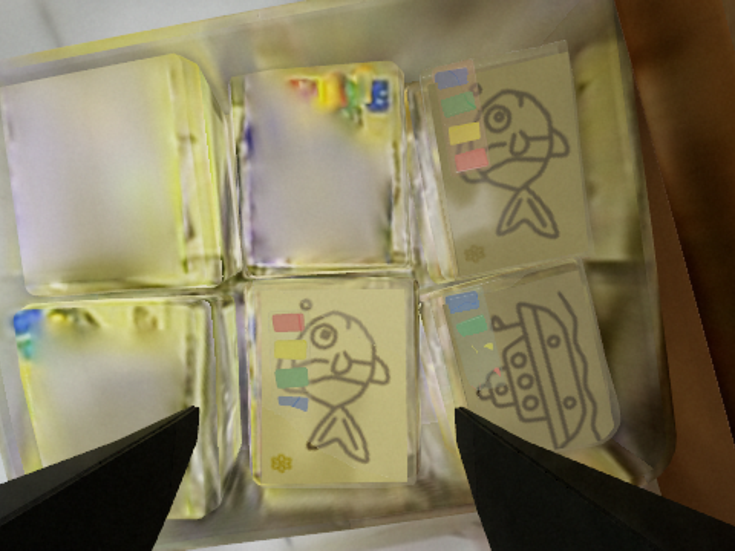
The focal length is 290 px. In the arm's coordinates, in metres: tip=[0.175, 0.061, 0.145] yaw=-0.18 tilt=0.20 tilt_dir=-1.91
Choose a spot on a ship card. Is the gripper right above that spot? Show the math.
Ship card: pixel (529, 384)
Spot straight below the gripper: (337, 368)
Offset right in the picture ≈ 0.114 m
Offset up in the picture ≈ -0.013 m
Picture right, in the arm's axes = (cos(yaw), sin(yaw)) = (cos(-0.18), sin(-0.18)) = (0.984, -0.179)
Picture up, in the arm's axes = (-sin(yaw), cos(yaw)) = (0.179, 0.984)
Move = offset right * picture right + offset up * picture up = 0.114 * (0.984, -0.179) + (-0.013) * (0.179, 0.984) = (0.110, -0.033) m
Goal = tip + move = (0.175, 0.061) + (0.110, -0.033) = (0.285, 0.028) m
Distance to move = sqrt(0.110^2 + (-0.033)^2) = 0.115 m
Lined up (within 0.02 m)? 0.115 >= 0.02, so no
